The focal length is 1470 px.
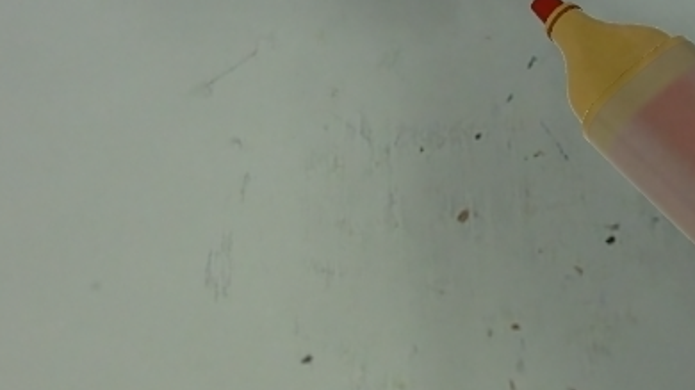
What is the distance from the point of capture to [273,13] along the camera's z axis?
0.35 m

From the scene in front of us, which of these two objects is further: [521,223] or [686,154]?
[521,223]

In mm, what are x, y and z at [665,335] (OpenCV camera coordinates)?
(64, 28, 296)

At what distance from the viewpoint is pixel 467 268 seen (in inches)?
12.28

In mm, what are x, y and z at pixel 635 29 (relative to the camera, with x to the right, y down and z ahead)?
(48, -28, 244)

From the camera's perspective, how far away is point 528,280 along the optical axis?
0.31 meters

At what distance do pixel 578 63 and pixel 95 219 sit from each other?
13.7 cm

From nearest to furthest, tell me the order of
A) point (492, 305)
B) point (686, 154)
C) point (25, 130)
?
point (686, 154) → point (492, 305) → point (25, 130)

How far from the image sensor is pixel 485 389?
0.30 meters

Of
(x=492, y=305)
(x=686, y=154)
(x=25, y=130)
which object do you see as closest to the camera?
(x=686, y=154)

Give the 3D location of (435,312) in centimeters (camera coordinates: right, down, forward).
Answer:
(1.9, 2.5, 30.9)

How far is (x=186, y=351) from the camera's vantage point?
1.044 ft

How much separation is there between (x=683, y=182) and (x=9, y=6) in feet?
0.67

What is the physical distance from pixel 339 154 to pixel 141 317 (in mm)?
57

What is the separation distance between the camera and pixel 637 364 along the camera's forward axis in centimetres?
29.5

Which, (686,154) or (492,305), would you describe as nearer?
(686,154)

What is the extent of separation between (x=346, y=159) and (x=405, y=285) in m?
0.03

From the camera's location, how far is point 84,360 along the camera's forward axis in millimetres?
323

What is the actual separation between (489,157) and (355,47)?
0.145ft

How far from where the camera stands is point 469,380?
30.1cm

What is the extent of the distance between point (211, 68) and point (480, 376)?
4.00 inches

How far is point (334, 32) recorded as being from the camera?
1.134ft
